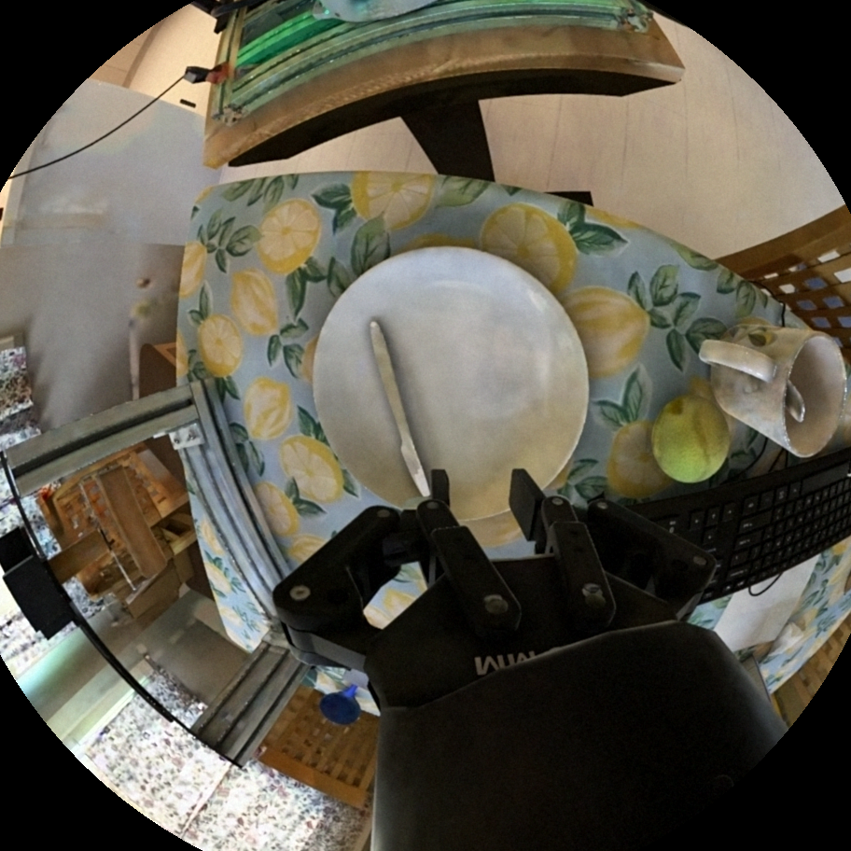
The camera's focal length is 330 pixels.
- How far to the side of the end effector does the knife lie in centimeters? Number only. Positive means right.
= -4.1
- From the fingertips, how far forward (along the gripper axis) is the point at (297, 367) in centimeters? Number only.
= 15.2
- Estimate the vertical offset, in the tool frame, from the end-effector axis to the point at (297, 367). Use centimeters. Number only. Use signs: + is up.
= 5.0
